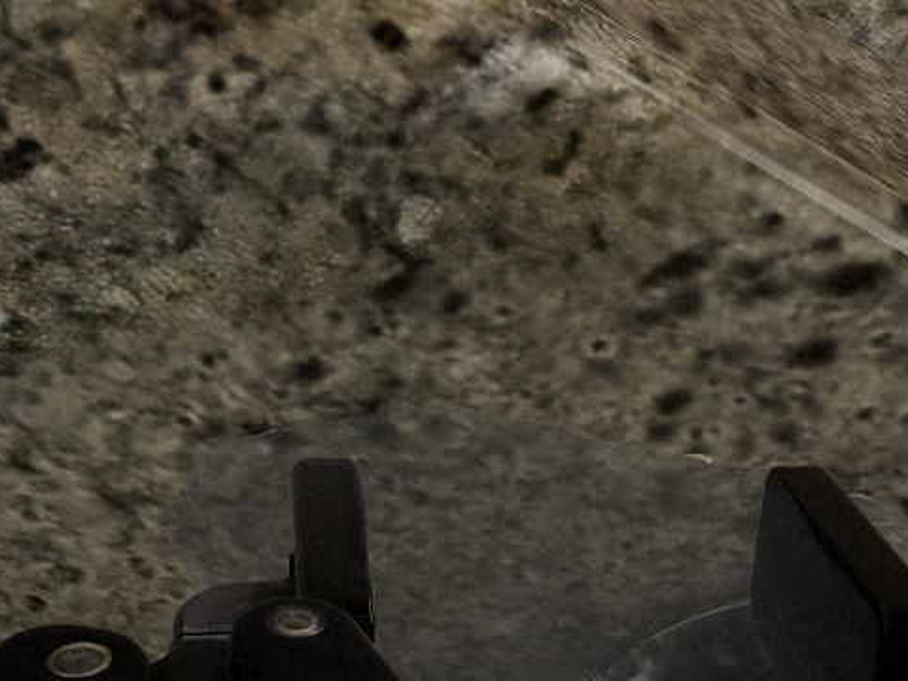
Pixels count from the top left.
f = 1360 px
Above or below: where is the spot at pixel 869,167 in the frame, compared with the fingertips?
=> Above.
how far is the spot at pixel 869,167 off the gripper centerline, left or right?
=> Right by 11.2 cm.
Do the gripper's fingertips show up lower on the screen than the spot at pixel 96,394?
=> Yes.
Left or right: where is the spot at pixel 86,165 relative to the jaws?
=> Left.
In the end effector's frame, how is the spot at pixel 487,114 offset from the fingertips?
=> Right by 0.8 cm, then up by 3.2 cm, then forward by 13.1 cm.
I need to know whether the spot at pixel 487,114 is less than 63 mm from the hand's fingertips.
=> No.
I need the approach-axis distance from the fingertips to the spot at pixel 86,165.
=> Approx. 15.0 cm.
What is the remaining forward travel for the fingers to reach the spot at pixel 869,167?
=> Approx. 18.1 cm.
